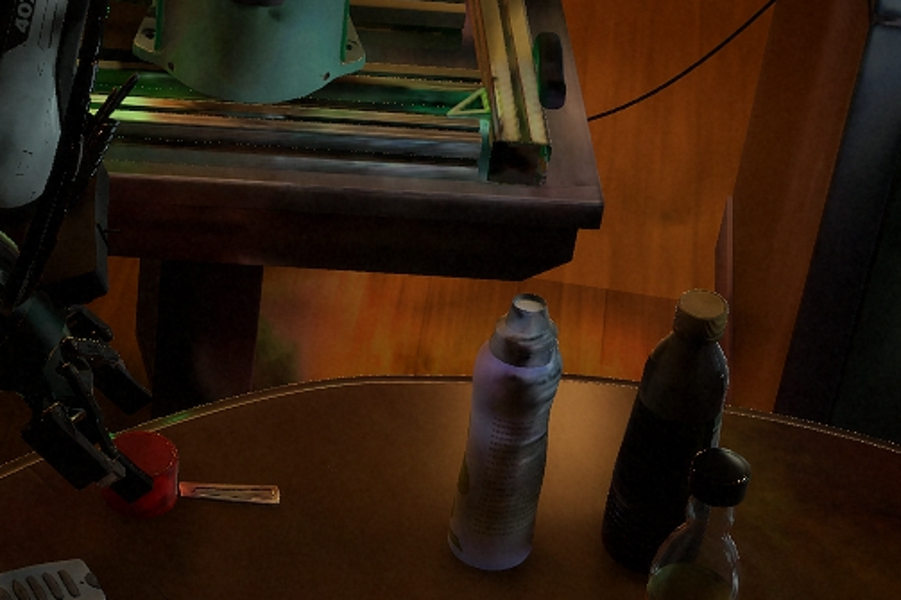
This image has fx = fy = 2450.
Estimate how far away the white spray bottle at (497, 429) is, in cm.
161.3
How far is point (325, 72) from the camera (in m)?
1.970
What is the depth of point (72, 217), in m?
1.535
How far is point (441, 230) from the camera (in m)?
1.992
